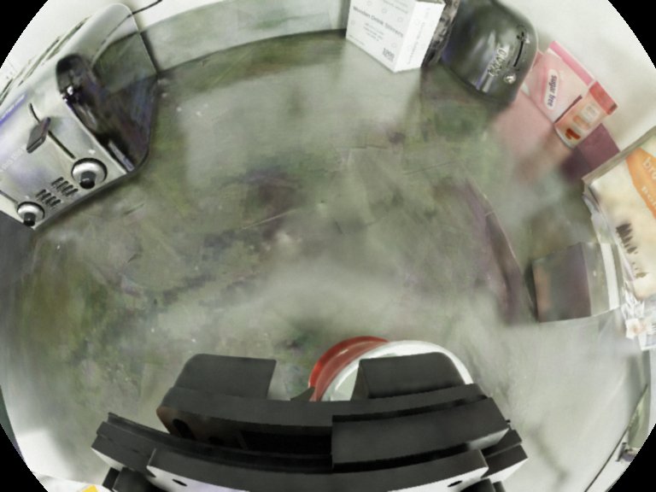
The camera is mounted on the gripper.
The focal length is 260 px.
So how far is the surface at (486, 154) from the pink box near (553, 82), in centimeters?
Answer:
34.7 cm.
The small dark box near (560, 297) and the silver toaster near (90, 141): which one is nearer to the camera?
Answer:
The silver toaster.
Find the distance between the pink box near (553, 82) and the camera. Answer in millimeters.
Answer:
326 mm.
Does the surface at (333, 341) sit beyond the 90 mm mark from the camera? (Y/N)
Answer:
Y.
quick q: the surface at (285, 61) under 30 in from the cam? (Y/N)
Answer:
Y.
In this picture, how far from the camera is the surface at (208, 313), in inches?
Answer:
8.7 in.
